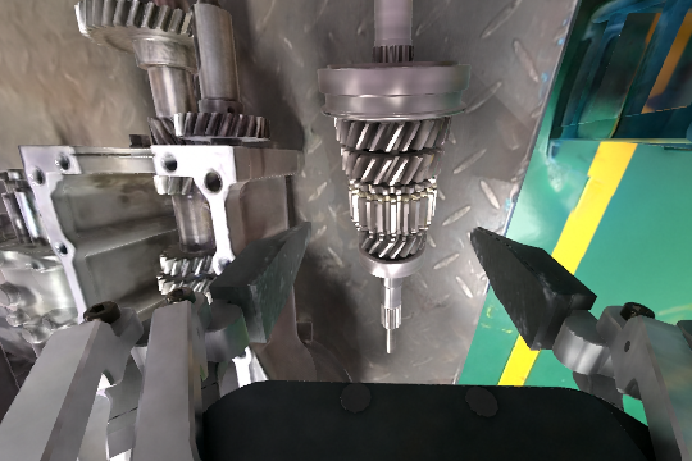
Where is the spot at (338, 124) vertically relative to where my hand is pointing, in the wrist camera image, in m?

up: 0.046

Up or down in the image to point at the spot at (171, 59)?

up

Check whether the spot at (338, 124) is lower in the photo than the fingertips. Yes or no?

no

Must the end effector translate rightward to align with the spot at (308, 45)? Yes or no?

no

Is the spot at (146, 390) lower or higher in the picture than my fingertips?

lower

